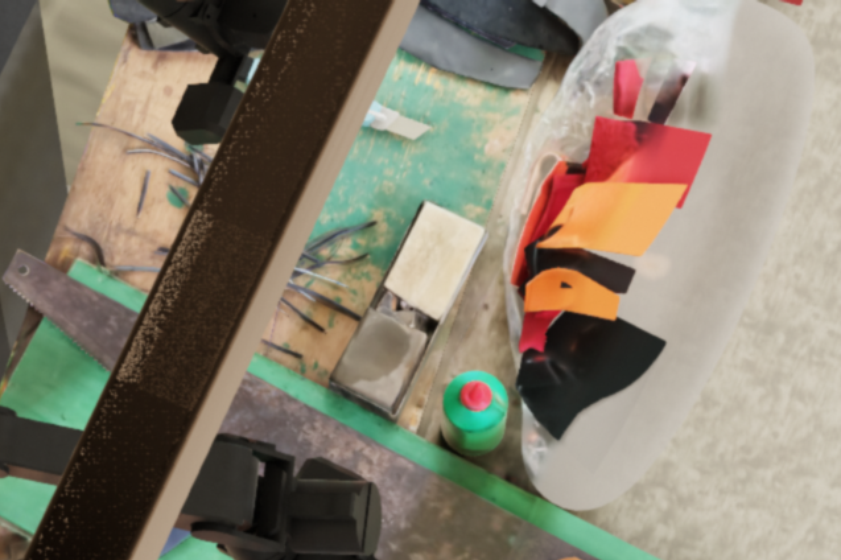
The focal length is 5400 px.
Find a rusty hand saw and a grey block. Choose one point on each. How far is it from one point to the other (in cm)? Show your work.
Rusty hand saw: pixel (432, 548), depth ≈ 440.1 cm
Grey block: pixel (391, 369), depth ≈ 441.6 cm
Offset in the image plane ≈ 15.0 cm
Depth offset = 441.6 − 440.1 = 1.5 cm
Straight-line distance = √(offset in the image plane² + depth offset²) = √(15.0² + 1.5²) = 15.1 cm
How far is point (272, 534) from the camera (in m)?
4.15
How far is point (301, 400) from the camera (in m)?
4.44
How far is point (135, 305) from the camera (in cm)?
446.7
